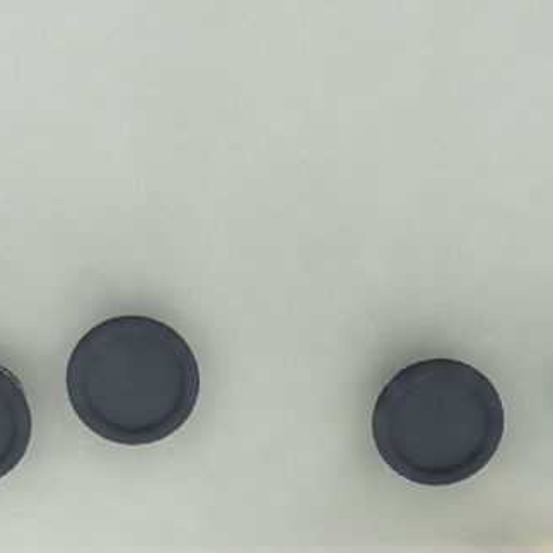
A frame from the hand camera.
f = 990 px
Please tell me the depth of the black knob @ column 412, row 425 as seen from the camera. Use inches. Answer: 7.3
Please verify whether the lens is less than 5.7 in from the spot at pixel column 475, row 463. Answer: no
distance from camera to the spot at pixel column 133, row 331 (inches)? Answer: 7.1
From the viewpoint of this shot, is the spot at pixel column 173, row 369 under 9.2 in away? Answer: yes
